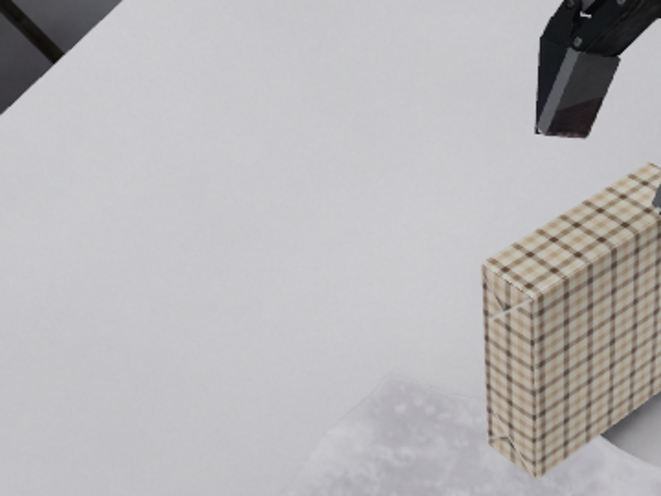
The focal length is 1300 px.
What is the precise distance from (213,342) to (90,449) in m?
0.080

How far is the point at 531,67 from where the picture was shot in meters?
0.772

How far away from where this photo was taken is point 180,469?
0.616m

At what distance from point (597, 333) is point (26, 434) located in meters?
0.284

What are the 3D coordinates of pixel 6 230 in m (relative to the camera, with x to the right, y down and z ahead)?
(-0.184, -0.010, 0.746)

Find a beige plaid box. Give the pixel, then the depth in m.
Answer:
(560, 322), 0.518 m

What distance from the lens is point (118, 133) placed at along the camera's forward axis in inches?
31.06

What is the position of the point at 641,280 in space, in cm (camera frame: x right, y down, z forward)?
(12.9, 1.3, 54.2)

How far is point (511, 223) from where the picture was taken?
0.689 m

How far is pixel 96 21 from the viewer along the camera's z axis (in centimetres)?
220.6

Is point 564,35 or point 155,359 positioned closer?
point 564,35

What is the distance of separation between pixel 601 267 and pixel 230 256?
0.807 feet

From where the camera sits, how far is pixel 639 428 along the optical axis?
0.592m

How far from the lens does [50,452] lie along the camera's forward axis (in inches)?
24.98

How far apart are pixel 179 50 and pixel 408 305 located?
0.891ft

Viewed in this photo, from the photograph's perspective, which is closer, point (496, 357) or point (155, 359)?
point (496, 357)

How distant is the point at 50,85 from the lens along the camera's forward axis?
0.832 metres

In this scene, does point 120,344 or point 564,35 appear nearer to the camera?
point 564,35
